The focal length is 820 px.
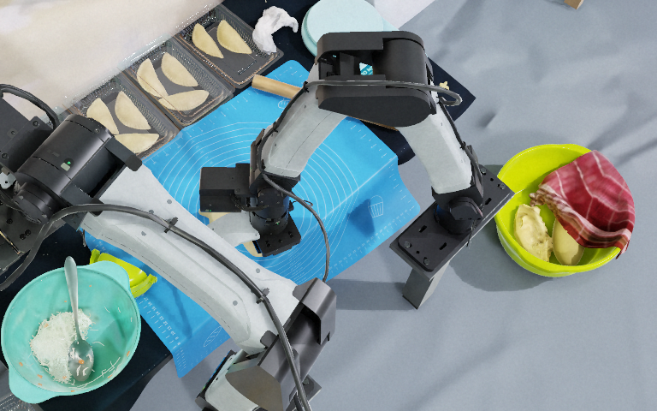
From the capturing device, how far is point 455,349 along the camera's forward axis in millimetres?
1506

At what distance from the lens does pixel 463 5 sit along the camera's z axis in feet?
6.191

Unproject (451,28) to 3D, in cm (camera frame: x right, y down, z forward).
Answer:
(28.1, -40.4, 187.1)

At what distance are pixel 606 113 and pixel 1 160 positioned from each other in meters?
1.440

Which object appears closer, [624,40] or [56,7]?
[56,7]

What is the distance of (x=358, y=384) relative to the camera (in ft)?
4.804

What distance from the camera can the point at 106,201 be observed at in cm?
63.8

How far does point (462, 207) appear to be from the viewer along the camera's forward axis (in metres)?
1.126

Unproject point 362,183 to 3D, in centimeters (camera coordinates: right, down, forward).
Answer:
(5.8, -3.8, 140.9)

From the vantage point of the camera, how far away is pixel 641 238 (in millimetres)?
1645

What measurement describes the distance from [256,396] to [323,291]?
126 millimetres

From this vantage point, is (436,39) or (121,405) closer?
(121,405)

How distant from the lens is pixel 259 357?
0.663m

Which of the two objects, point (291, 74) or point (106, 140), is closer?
point (106, 140)

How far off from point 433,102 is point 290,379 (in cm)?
39.4

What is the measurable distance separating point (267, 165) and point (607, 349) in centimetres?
82.8

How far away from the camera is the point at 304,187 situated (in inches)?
54.89
